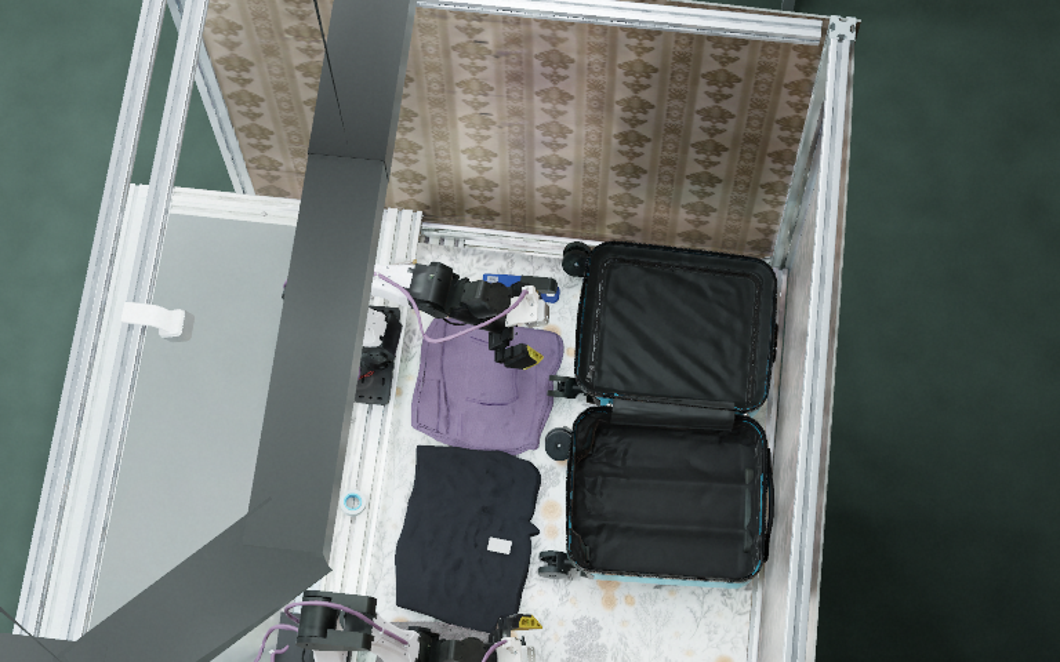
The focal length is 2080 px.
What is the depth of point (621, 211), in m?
4.05
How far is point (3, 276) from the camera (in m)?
4.97
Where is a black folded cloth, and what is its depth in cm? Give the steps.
Pixel: (486, 570)
Endpoints: (450, 624), (486, 449)
Span in the image = sqrt((486 - 450)^2 + (624 - 449)^2) = 179 px
True span: about 34.2 cm
Distance = focal length * true span / span in the image = 2080 * 34.2 / 179 = 397.4 cm
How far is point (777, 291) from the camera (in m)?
4.11
